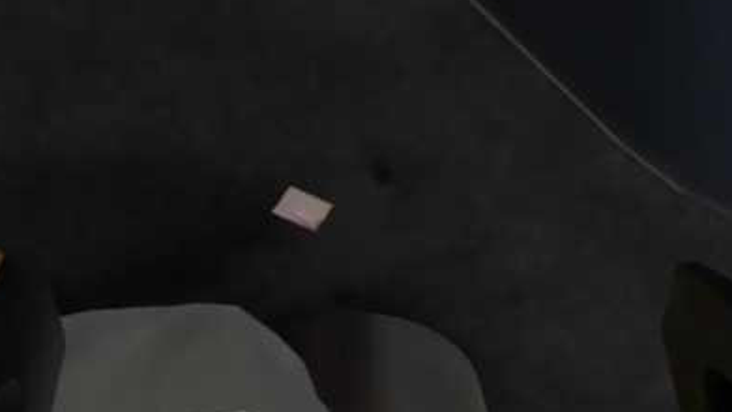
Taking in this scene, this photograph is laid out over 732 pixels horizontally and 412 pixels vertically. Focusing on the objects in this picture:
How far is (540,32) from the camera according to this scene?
21.1 centimetres

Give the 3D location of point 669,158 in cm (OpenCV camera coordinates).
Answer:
(9.1, -1.4, 23.7)

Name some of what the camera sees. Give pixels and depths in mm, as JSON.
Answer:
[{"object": "paper scrap", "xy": [309, 206], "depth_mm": 727}]

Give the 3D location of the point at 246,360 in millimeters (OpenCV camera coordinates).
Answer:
(-83, 106, 553)

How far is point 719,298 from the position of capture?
3.91 inches

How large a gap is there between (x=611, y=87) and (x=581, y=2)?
0.096 ft

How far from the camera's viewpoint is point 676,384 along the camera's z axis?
0.12 meters

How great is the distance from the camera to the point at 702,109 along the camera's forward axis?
0.727 ft

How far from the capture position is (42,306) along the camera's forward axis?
0.11 metres

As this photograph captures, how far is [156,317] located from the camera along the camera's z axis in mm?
636

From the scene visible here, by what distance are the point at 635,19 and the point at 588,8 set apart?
0.01 metres

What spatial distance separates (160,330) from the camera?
1.962 feet

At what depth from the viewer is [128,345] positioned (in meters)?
0.58
